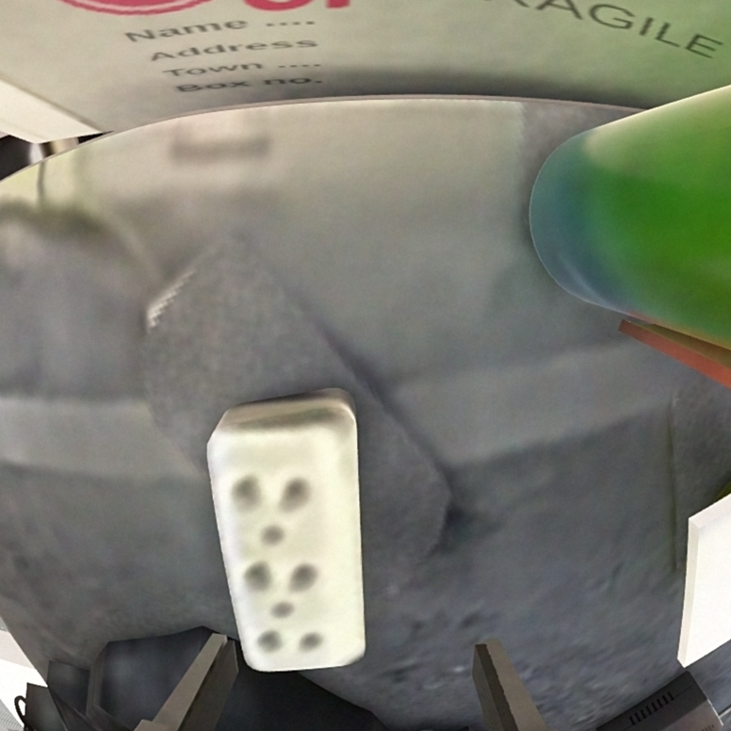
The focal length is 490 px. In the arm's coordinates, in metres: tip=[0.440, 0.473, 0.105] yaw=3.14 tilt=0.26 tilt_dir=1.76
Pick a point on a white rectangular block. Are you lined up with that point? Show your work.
White rectangular block: pixel (282, 468)
Going straight down, the gripper lands at: (351, 576)
Gap right in the image ≈ -0.021 m
Gap up in the image ≈ 0.045 m
Image right, in the arm's axes = (cos(yaw), sin(yaw)) = (cos(3.14), sin(3.14)) = (-1.000, 0.002)
Image up, in the arm's axes = (-sin(yaw), cos(yaw)) = (-0.002, -1.000)
Move = gap right × image right + gap up × image up = -0.021 × (-1.000, 0.002) + 0.045 × (-0.002, -1.000) = (0.021, -0.045) m
New position = tip + move = (0.440, 0.473) + (0.021, -0.045) = (0.461, 0.428) m
Distance to move = √(0.021² + (-0.045)²) = 0.050 m
Lined up (within 0.02 m)? 0.050 ≥ 0.02, so no
